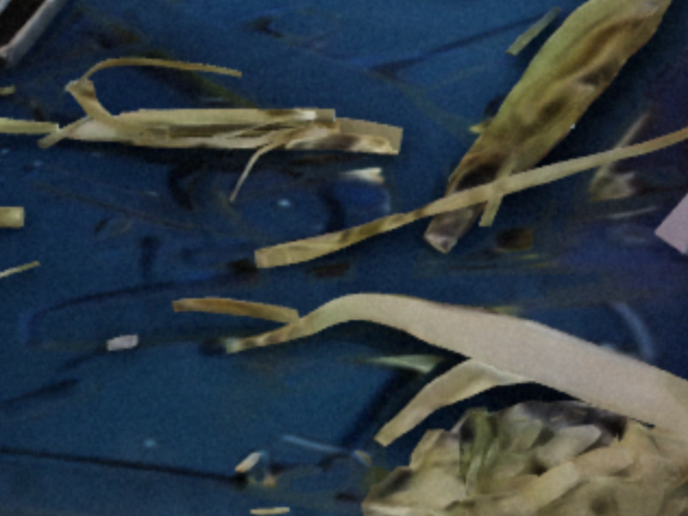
pixel (x=35, y=25) z-depth ... 0.588 m
pixel (x=523, y=155) depth ... 0.492 m
estimated 3D distance, pixel (x=408, y=281) to pixel (x=523, y=155) ... 0.080 m
distance from camera to pixel (x=318, y=436) ... 0.410 m
depth order pixel (x=408, y=281) vs pixel (x=488, y=70) - farther ... pixel (x=488, y=70)
depth at pixel (x=558, y=323) ... 0.445 m
pixel (x=96, y=447) depth value ... 0.410 m
real distance pixel (x=488, y=70) to pixel (x=35, y=25) ... 0.232 m
